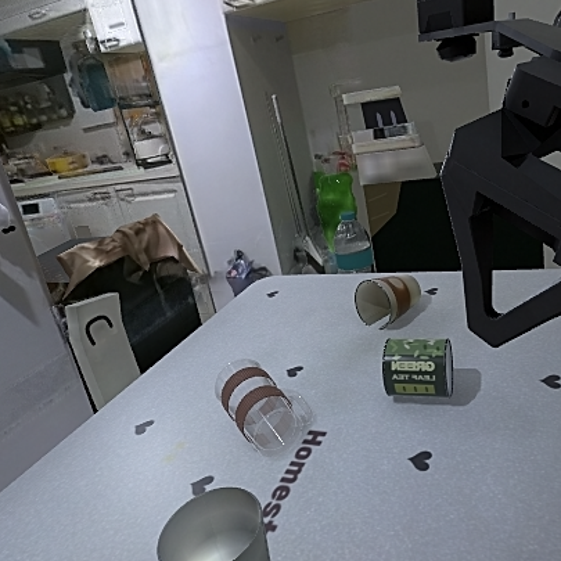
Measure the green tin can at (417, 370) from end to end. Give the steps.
True size ≈ 7.0 cm
Opposite edges: (417, 339), (417, 397)
Size in pixels = 397 − 339 = 58 px
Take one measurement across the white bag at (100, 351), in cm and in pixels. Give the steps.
True size ≈ 14.7 cm
Opposite edges: (77, 358), (130, 344)
Size in pixels = √((130 − 77)² + (358 − 344)²) = 55 px
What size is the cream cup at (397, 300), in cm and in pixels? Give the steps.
True size ≈ 11.6 cm
Opposite edges: (356, 308), (421, 296)
Size in pixels = √((421 − 356)² + (308 − 296)²) = 66 px
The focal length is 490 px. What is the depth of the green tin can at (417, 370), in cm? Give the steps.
Depth = focal length × true size / size in pixels = 490 × 7.0 / 58 = 59.1 cm
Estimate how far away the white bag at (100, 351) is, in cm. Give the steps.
Depth = focal length × true size / size in pixels = 490 × 14.7 / 55 = 131.0 cm
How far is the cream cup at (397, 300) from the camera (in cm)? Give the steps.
Depth = focal length × true size / size in pixels = 490 × 11.6 / 66 = 86.1 cm
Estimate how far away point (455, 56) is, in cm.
21.8
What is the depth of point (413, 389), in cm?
59.5
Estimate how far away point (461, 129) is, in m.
0.156
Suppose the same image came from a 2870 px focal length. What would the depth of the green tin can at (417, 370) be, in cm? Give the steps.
Depth = focal length × true size / size in pixels = 2870 × 7.0 / 58 = 346.4 cm
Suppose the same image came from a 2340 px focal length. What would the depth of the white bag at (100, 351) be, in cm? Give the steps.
Depth = focal length × true size / size in pixels = 2340 × 14.7 / 55 = 625.4 cm
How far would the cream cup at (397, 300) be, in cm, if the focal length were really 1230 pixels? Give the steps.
Depth = focal length × true size / size in pixels = 1230 × 11.6 / 66 = 216.2 cm
